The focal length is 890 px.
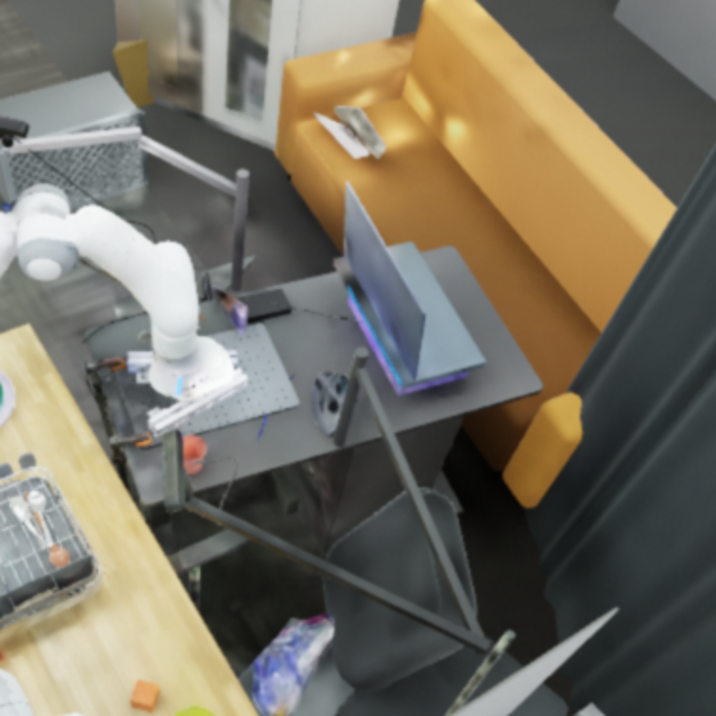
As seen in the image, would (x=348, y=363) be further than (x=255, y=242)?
No

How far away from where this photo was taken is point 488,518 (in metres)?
3.209

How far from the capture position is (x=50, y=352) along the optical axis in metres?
3.357

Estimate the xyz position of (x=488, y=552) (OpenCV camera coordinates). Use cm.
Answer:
(46.0, 68.7, 312.2)

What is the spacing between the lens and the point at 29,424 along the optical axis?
232.5 cm

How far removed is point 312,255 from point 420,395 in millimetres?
1507

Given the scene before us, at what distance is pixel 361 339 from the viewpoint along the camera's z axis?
8.614 feet

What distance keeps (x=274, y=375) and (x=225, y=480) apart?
1.191 ft

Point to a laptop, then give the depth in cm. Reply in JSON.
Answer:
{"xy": [412, 320], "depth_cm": 227.5}

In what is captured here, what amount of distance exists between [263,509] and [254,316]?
2.692ft

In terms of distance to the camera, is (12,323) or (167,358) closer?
(167,358)

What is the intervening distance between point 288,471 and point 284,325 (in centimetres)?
62.7

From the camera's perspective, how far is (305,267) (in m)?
3.837

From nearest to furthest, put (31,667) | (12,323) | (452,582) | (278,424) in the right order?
(452,582)
(31,667)
(278,424)
(12,323)

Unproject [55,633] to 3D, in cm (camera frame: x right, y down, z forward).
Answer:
(-70.6, 64.2, 198.7)

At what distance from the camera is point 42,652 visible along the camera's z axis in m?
1.954

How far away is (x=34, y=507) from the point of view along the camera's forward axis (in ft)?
6.944

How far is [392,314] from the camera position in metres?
2.419
